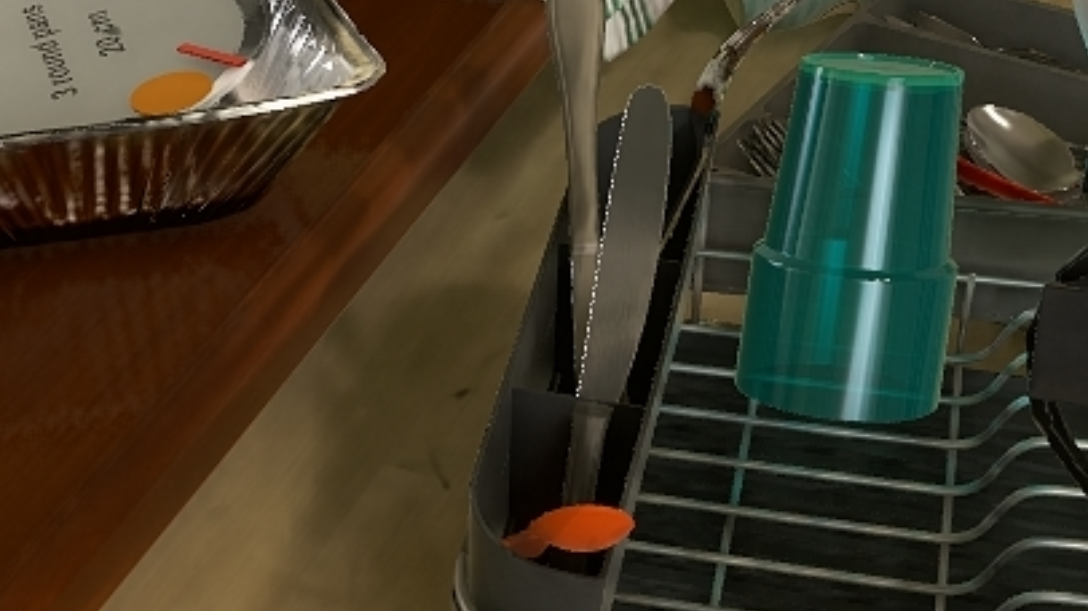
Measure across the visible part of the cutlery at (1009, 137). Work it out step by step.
Real span ~ 6.3 cm
Endpoints: (979, 107), (1062, 189)
Span in the image = sqrt((1062 - 979)**2 + (189 - 107)**2) = 117 px
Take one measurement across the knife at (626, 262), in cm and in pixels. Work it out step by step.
Real span ~ 11.7 cm
Endpoints: (604, 401), (656, 88)
Span in the image = sqrt((656 - 604)**2 + (401 - 88)**2) = 317 px
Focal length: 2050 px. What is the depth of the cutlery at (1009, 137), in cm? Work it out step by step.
Distance from the camera = focal length * real span / span in the image = 2050 * 6.3 / 117 = 110.4 cm
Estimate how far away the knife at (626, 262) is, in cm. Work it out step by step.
Distance from the camera = focal length * real span / span in the image = 2050 * 11.7 / 317 = 75.7 cm
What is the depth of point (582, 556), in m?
0.741
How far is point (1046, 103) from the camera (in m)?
1.120
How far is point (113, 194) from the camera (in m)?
0.792
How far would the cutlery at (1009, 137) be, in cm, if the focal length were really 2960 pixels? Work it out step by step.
Distance from the camera = focal length * real span / span in the image = 2960 * 6.3 / 117 = 159.4 cm
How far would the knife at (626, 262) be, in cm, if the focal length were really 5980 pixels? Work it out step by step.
Distance from the camera = focal length * real span / span in the image = 5980 * 11.7 / 317 = 220.7 cm
